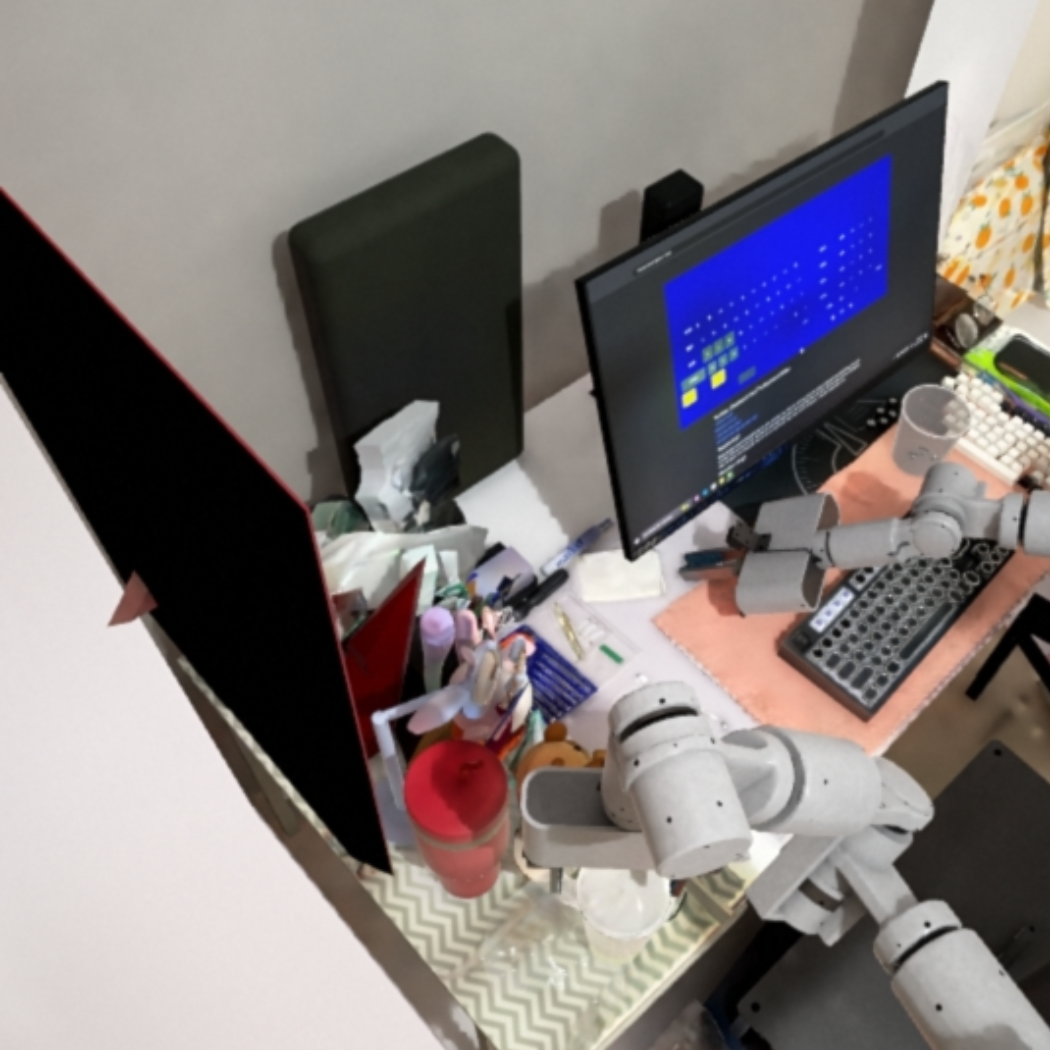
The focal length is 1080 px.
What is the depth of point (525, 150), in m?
1.216
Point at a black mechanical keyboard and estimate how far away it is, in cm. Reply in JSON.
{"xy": [897, 617], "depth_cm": 132.3}
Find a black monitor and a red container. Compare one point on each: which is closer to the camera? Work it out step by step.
Black monitor: pixel (707, 366), depth ≈ 115.1 cm
Red container: pixel (446, 833), depth ≈ 95.3 cm
Compare the depths: 95.3 < 115.1
Closer to the camera: red container
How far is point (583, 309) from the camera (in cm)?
100.2
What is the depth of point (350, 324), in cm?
105.1
